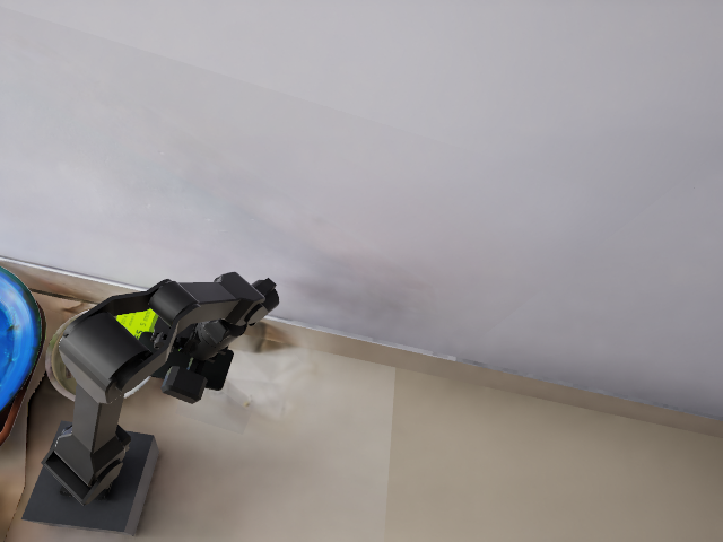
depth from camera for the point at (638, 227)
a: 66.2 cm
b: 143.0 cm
a
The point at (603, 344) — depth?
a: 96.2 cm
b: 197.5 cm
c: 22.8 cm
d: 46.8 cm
a
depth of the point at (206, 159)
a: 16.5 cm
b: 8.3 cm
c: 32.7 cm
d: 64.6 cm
d
